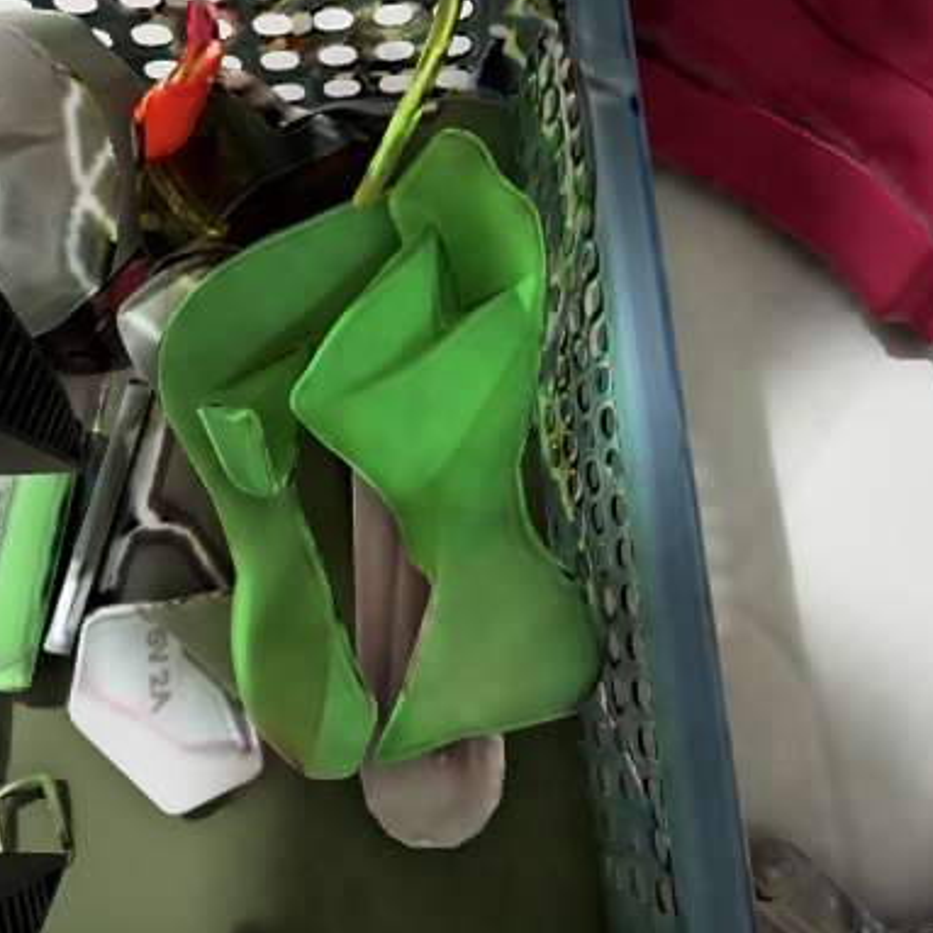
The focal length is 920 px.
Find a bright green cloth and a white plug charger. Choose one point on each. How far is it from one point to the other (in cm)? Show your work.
Bright green cloth: pixel (422, 313), depth ≈ 20.6 cm
White plug charger: pixel (164, 683), depth ≈ 23.1 cm
Difference across the image ≈ 11.1 cm
Depth difference = 23.1 - 20.6 = 2.5 cm
Distance = √(difference across the image² + depth difference²) = √(11.1² + 2.5²) = 11.4 cm
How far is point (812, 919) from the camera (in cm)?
23.0
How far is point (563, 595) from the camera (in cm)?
21.4
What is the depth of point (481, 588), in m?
0.211
